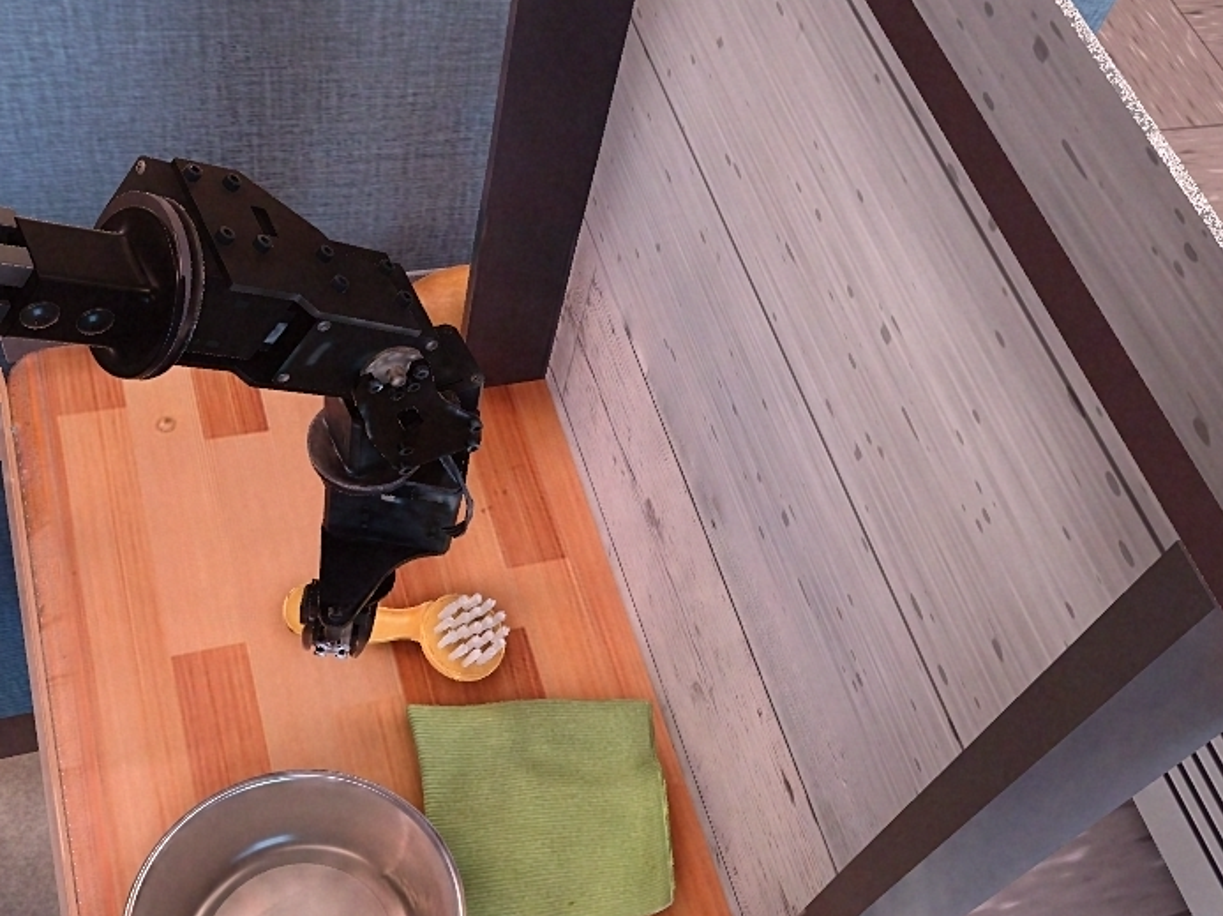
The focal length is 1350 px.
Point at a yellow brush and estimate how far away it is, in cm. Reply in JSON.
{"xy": [466, 646], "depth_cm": 57.1}
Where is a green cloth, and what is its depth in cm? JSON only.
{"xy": [577, 809], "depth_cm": 56.6}
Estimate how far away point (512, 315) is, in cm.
63.5
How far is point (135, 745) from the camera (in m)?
0.546
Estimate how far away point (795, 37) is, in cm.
39.0
